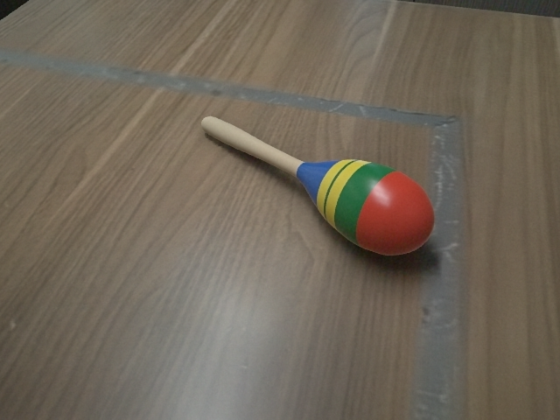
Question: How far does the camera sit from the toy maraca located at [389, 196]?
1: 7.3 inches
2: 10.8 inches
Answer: 2: 10.8 inches

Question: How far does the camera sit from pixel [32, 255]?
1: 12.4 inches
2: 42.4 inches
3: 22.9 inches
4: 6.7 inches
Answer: 1: 12.4 inches

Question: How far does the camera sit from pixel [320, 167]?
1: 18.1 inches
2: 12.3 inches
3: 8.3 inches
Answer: 2: 12.3 inches

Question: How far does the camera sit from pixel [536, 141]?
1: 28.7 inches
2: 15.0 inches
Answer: 2: 15.0 inches

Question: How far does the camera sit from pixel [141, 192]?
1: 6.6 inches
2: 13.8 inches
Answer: 2: 13.8 inches

